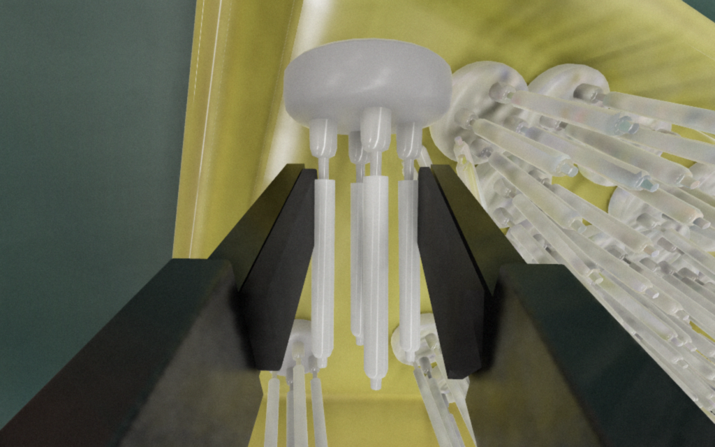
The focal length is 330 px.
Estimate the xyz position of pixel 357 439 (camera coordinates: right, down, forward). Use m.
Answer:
(0.000, 0.132, 0.199)

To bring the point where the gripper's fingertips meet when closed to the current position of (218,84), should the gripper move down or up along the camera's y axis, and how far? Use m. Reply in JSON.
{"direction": "up", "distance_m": 0.027}

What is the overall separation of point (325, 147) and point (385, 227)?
0.072 feet

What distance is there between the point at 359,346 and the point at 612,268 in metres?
0.128

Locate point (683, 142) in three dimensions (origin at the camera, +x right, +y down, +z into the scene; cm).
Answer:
(9.6, -2.4, 9.6)

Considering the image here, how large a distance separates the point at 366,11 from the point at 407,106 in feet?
0.198

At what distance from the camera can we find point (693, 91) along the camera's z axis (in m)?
0.120

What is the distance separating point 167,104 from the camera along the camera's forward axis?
0.398 feet

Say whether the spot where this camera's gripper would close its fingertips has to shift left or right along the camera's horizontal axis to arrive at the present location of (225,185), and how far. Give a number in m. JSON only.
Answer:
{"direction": "left", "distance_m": 0.043}

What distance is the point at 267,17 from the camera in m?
0.087

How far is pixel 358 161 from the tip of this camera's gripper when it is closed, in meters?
0.010

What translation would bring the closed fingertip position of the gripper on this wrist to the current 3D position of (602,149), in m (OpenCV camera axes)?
(0.070, -0.015, 0.019)

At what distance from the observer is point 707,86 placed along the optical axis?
0.114m

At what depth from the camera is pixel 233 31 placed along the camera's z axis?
0.075 m

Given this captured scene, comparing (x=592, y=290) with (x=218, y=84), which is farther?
(x=592, y=290)

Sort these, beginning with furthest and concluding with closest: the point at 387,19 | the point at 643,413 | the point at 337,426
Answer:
the point at 337,426 → the point at 387,19 → the point at 643,413

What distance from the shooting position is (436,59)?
0.196 feet

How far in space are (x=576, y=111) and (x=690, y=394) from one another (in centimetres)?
16.9

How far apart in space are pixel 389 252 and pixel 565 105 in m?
0.093

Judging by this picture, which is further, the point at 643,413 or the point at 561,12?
the point at 561,12

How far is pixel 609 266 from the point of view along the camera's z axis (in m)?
0.106

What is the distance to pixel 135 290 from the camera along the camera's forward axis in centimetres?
16.1

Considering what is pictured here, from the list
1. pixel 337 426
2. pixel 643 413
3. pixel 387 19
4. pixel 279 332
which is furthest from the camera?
pixel 337 426

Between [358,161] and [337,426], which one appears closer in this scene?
[358,161]

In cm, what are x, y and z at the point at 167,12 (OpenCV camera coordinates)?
(-6.2, -6.9, 10.7)

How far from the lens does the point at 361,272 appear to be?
83 mm
